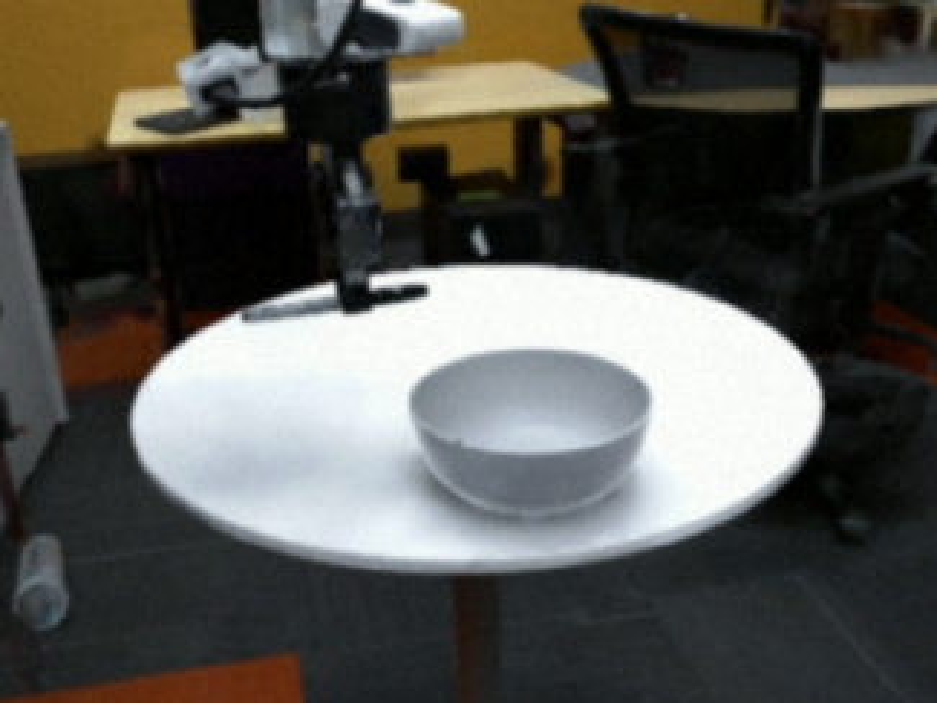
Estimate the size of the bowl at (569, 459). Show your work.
True size ≈ 15.2 cm
Opposite edges: (415, 432), (645, 432)
Apparent size = 645 - 415 = 230 px
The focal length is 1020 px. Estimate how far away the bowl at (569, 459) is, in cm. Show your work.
Depth = focal length · true size / apparent size = 1020 · 15.2 / 230 = 67.4 cm
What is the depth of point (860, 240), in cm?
169.5
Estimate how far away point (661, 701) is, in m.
1.55
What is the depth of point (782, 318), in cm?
192.6
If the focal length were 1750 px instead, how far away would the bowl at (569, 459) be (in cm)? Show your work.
Depth = focal length · true size / apparent size = 1750 · 15.2 / 230 = 115.7 cm
